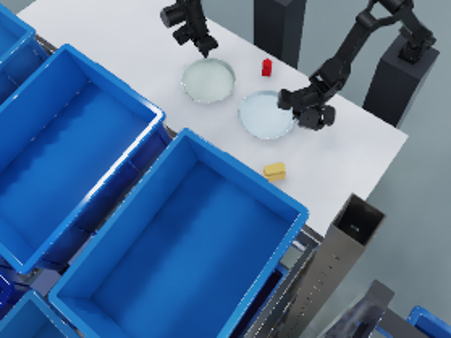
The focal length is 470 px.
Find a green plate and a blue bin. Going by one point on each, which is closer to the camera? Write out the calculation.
Green plate: pixel (212, 89), depth ≈ 156.4 cm
Blue bin: pixel (188, 207), depth ≈ 121.1 cm
Comparison: 121.1 < 156.4
Answer: blue bin
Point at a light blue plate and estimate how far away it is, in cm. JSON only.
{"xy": [257, 107], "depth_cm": 152.5}
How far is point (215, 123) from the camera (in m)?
1.50
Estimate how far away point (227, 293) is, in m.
1.11
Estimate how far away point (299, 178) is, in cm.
139.3
